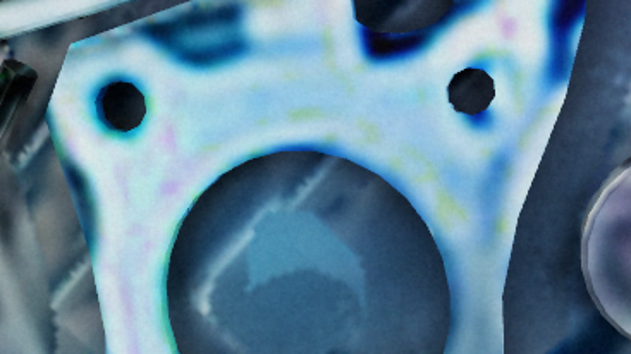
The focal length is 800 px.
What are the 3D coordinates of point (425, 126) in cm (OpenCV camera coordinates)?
(1.6, -0.7, 11.7)

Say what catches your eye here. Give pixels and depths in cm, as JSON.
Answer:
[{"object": "washer", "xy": [619, 215], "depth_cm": 11.3}, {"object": "metal gasket", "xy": [305, 90], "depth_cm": 12.2}]

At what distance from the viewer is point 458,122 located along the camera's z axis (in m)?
0.115

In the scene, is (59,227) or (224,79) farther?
(59,227)

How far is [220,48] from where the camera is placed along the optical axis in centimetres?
12.5

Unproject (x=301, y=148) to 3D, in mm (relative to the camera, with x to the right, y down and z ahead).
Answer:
(-2, -4, 123)

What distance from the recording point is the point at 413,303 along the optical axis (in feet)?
0.440

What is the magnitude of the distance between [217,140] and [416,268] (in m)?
0.039

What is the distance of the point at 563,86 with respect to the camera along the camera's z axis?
0.110 metres

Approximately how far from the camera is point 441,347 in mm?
134

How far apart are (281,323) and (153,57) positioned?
0.165 ft

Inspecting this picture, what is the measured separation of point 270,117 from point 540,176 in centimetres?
4.3

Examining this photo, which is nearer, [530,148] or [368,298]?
[530,148]

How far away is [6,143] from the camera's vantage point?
15.1cm

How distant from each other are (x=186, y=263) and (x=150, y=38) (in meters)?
0.041

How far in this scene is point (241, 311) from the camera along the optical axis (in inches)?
5.68

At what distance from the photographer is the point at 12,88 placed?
0.144 meters
